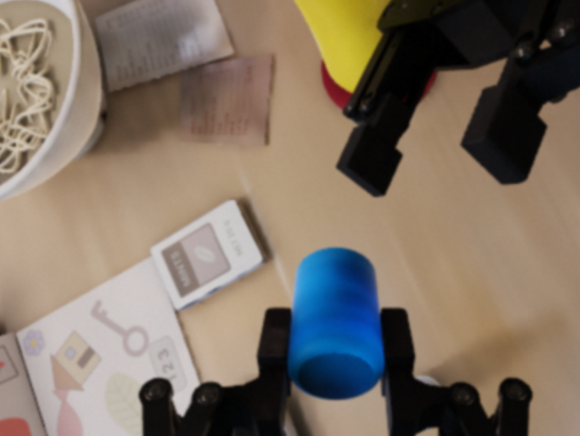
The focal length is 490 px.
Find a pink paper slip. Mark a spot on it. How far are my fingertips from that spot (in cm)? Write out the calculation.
Where the fingertips would meet: at (336, 333), depth: about 14.1 cm
Pink paper slip: at (235, 105), depth: about 40.5 cm
Ahead = object depth - fingertip depth = 40.5 - 14.1 = 26.4 cm
Right of the fingertips: about -8.5 cm
Down from the fingertips: about -13.8 cm
Straight-line distance = sqrt(ahead^2 + right^2 + down^2) = sqrt(26.4^2 + (-8.5)^2 + (-13.8)^2) = 31.0 cm
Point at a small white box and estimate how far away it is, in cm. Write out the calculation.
Pixel: (216, 260)
Opposite edges: (161, 280), (253, 228)
Size in pixels = sqrt((253 - 161)^2 + (280 - 228)^2) = 106 px
Physical size: about 8.8 cm
Distance from the camera = focal length * physical size / size in pixels = 490 * 8.8 / 106 = 40.7 cm
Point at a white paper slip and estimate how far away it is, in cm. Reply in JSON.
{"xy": [146, 42], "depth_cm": 43.3}
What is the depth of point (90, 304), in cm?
42.0
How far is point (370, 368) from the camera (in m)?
0.12
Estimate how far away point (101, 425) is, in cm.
40.6
